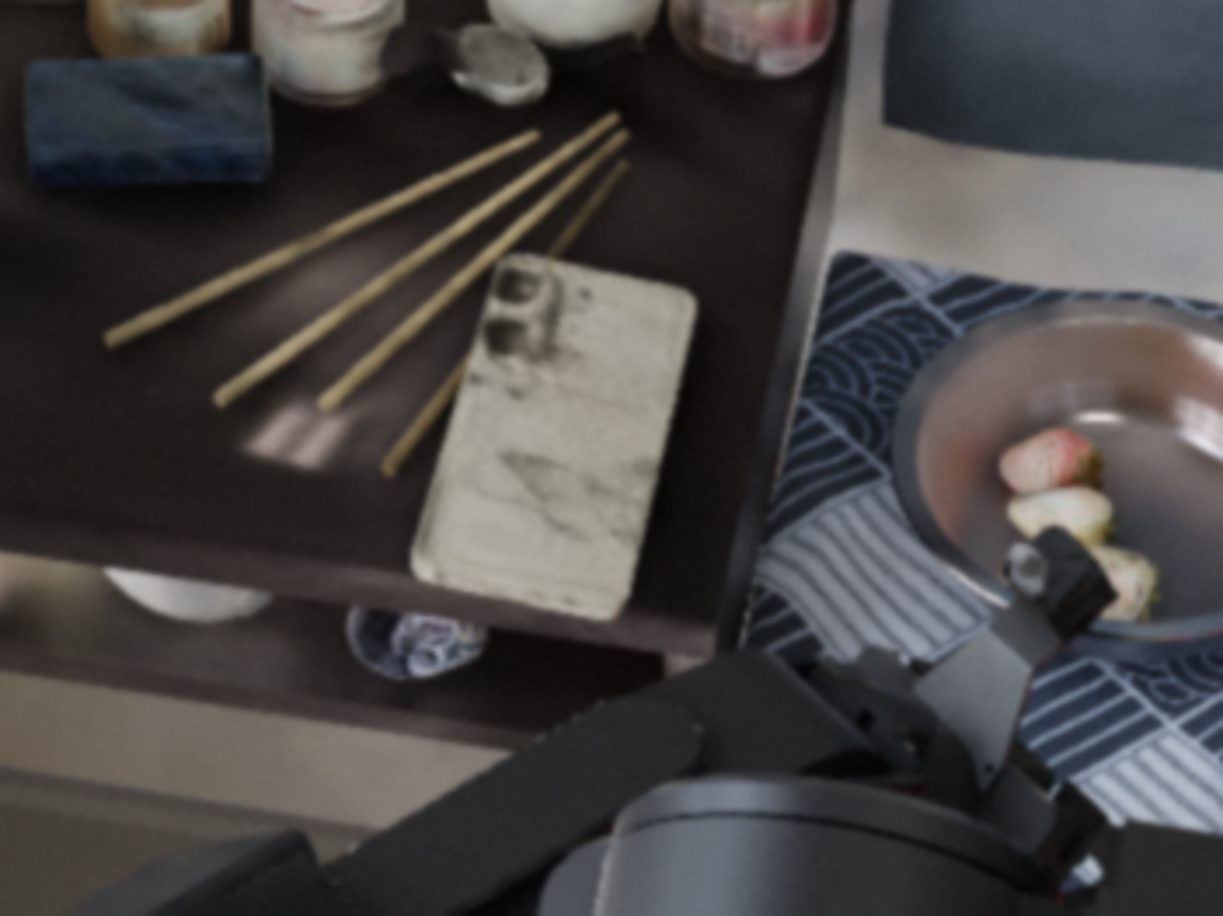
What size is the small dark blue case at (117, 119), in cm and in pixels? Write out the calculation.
True size ≈ 8.9 cm
Edge pixels: (28, 122), (267, 116)
Size in pixels = √((267 - 28)² + (122 - 116)²) = 239 px
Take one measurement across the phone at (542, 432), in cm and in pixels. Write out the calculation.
True size ≈ 7.7 cm
Edge pixels: (453, 410), (661, 461)
Size in pixels = √((661 - 453)² + (461 - 410)²) = 214 px
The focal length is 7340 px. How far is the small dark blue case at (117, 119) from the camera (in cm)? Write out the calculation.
Depth = focal length · true size / size in pixels = 7340 · 8.9 / 239 = 273.3 cm
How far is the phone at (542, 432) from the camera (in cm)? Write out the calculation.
Depth = focal length · true size / size in pixels = 7340 · 7.7 / 214 = 264.1 cm
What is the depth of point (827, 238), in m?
2.939
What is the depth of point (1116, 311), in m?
2.777
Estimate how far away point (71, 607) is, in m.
2.744
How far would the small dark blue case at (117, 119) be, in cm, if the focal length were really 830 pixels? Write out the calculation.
Depth = focal length · true size / size in pixels = 830 · 8.9 / 239 = 30.9 cm
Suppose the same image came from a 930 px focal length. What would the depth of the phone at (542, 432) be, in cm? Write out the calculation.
Depth = focal length · true size / size in pixels = 930 · 7.7 / 214 = 33.5 cm
